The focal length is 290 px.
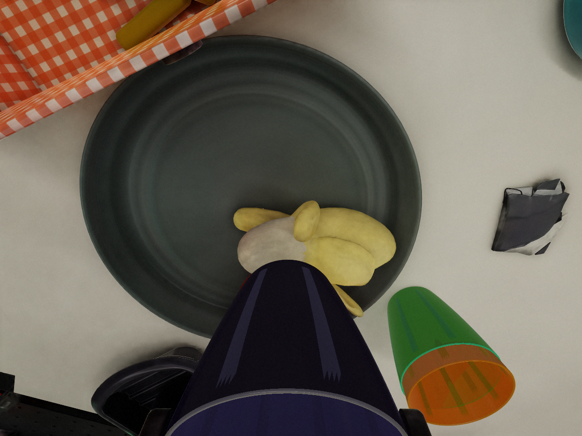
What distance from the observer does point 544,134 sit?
9.03 inches

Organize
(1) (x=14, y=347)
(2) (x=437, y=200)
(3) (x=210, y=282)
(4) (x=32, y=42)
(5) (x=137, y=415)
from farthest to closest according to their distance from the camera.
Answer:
(5) (x=137, y=415)
(1) (x=14, y=347)
(3) (x=210, y=282)
(2) (x=437, y=200)
(4) (x=32, y=42)

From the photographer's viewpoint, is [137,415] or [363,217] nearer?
[363,217]

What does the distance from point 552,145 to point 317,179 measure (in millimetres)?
189

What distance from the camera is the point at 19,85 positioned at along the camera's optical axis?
189 mm

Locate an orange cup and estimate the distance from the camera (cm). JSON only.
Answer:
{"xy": [454, 375], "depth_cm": 25.9}

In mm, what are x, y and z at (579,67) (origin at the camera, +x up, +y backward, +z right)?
(107, -209, 206)

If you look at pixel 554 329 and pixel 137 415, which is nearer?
pixel 554 329

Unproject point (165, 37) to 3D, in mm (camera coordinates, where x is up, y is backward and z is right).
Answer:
(75, -121, -52)

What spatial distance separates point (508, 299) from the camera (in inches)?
11.98

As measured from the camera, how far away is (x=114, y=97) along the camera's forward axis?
17.9cm

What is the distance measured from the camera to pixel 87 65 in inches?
7.71

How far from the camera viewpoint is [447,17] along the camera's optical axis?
19.4 centimetres

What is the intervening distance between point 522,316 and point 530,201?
0.479ft

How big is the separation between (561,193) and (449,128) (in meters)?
0.116

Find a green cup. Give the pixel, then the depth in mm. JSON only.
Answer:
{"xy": [421, 330], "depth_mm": 233}

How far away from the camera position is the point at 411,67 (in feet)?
0.679

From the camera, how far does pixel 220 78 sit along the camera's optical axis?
0.661ft

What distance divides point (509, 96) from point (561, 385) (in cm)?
38.3
